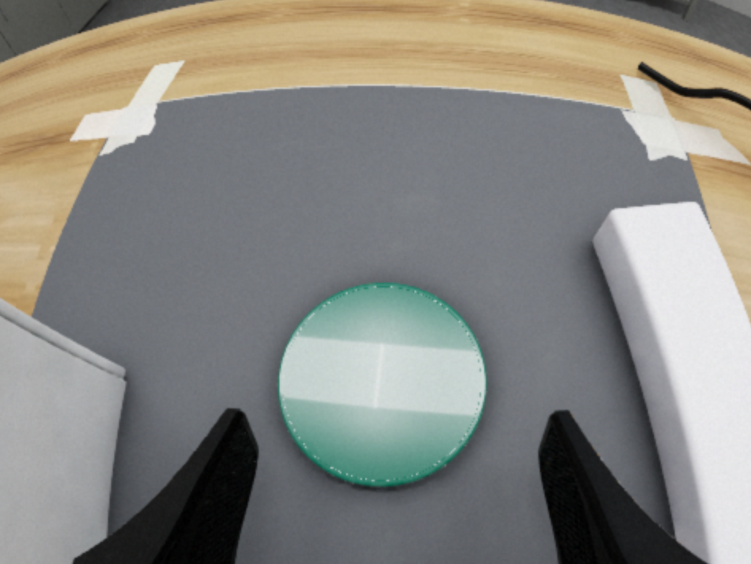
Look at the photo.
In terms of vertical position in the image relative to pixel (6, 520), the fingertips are further up.
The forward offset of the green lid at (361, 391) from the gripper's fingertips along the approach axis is 1.5 inches.
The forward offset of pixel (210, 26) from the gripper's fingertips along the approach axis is 11.8 inches.
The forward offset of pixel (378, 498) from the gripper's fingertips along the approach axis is 0.3 inches.
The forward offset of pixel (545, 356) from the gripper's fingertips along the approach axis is 2.2 inches.
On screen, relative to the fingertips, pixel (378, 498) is lower.
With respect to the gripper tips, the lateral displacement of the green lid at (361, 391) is 0.6 inches left.
